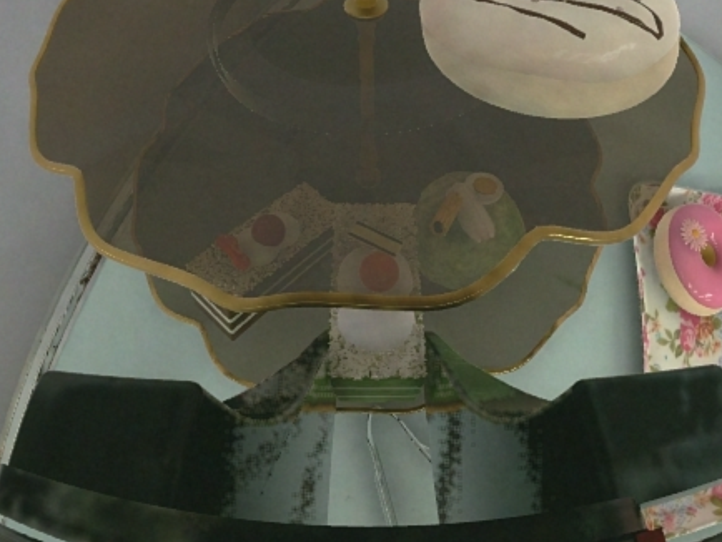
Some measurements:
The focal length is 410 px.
The pink donut seen at x=682, y=253 is how far from the camera? Answer in a sentence. The pink donut seen at x=682, y=253 lies at roughly 7.1 inches from the camera.
Need the farther of the spot at x=10, y=193 and the spot at x=534, y=42 from the camera. Answer in a sentence. Measured from the camera, the farther of the spot at x=10, y=193 and the spot at x=534, y=42 is the spot at x=10, y=193.
depth from camera for the white striped donut seen at x=584, y=60
Answer in a sentence. The white striped donut seen at x=584, y=60 appears at a camera distance of 2.6 inches.
Kindly provide the distance between the pink donut seen at x=682, y=253 and the white striped donut seen at x=584, y=60. Answer in a sentence. Taking depth into account, the pink donut seen at x=682, y=253 and the white striped donut seen at x=584, y=60 are 7.1 inches apart.
From where the camera stands, is the spot at x=448, y=32 or the spot at x=340, y=361 closer? Answer in a sentence. Between the spot at x=448, y=32 and the spot at x=340, y=361, the one that comes first in depth is the spot at x=448, y=32.
